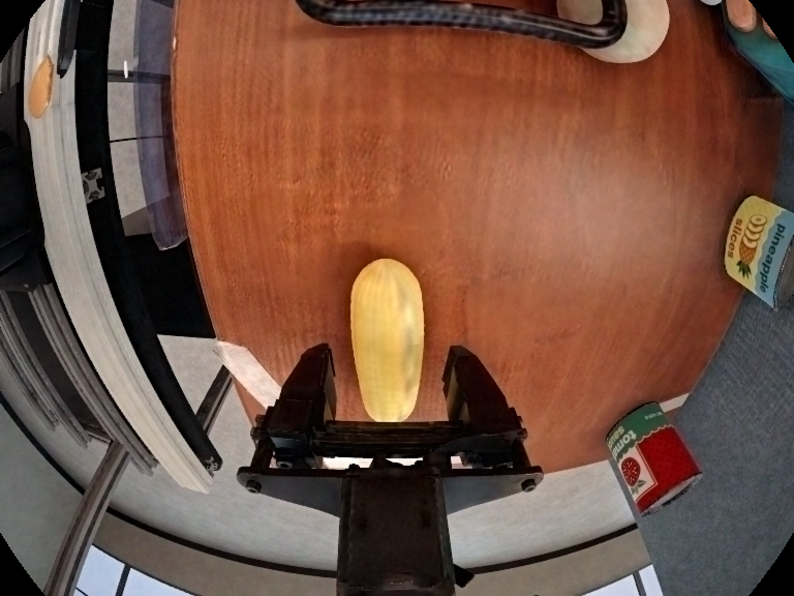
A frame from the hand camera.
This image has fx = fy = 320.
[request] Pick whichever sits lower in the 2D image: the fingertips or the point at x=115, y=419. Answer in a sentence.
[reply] In the 2D image, the point at x=115, y=419 appears lower than the fingertips.
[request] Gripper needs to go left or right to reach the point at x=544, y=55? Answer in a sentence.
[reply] To reach the point at x=544, y=55, the hand has to go right.
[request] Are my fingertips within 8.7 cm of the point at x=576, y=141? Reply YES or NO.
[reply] NO.
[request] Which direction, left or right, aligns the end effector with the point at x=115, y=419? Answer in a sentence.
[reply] From the hand's current position, the point at x=115, y=419 is to the left.
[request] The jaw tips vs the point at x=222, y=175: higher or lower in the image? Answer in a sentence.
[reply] The jaw tips are lower in the image.
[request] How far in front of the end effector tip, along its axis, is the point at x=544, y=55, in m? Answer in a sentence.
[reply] To be level with the point at x=544, y=55, the gripper must still advance 0.020 m.
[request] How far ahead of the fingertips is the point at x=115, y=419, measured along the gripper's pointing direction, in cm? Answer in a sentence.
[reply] Moving straight along its axis, the tool tip reaches the level of the point at x=115, y=419 after 1.2 cm.
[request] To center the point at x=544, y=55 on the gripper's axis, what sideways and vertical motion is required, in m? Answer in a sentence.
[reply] The sideways and vertical offset from the gripper's axis to the point at x=544, y=55 is 0.062 m to the right and 0.132 m up.
